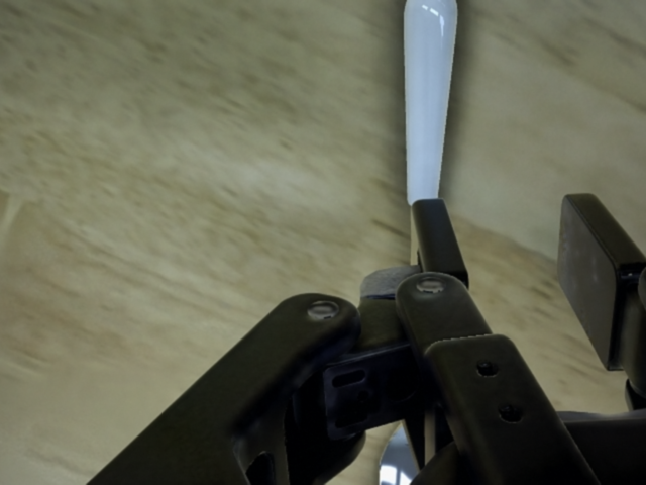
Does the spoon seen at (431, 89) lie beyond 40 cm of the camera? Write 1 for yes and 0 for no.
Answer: 0
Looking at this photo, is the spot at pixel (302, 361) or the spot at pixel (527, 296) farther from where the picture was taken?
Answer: the spot at pixel (527, 296)
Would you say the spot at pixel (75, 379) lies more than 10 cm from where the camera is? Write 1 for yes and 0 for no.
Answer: 1
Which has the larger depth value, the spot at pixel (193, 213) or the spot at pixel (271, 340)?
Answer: the spot at pixel (193, 213)
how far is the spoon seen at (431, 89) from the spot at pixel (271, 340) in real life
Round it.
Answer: approx. 11 cm
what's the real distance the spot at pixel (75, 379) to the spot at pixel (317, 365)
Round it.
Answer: approx. 16 cm
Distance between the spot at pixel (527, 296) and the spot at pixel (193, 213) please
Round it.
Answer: approx. 11 cm
